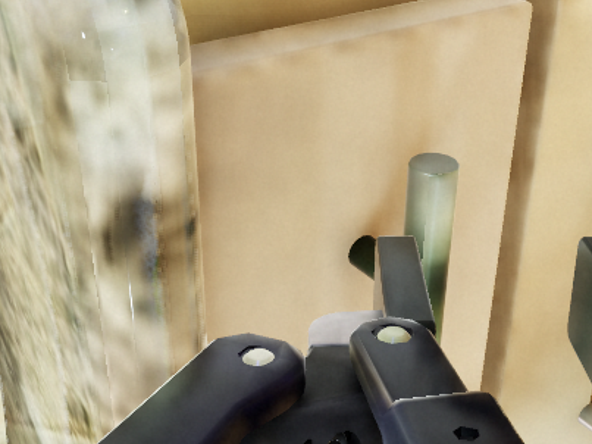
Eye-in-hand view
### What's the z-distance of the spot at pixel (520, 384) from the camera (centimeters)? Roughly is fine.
32 centimeters, roughly.

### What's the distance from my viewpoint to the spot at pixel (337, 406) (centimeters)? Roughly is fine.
Approximately 12 centimeters.

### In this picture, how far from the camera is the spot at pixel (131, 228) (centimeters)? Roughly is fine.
It's about 16 centimeters away.

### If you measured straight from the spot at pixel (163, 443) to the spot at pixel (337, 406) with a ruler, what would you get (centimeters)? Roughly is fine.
It's about 3 centimeters.

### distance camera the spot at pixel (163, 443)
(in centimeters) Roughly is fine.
I'd estimate 10 centimeters.

